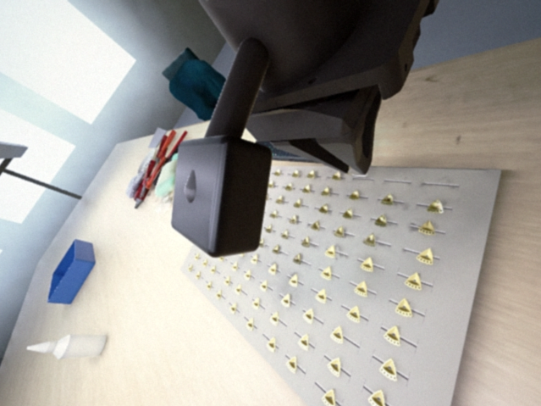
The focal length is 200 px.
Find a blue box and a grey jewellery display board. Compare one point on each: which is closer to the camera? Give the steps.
Blue box: at (69, 269), depth ≈ 61.7 cm
Grey jewellery display board: at (450, 302), depth ≈ 12.1 cm
Depths: 12.1 < 61.7
Answer: grey jewellery display board
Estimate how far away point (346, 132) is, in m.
0.10
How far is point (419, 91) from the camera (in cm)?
20.9
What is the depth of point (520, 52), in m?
0.17
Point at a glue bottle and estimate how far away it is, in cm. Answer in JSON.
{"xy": [73, 349], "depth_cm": 35.1}
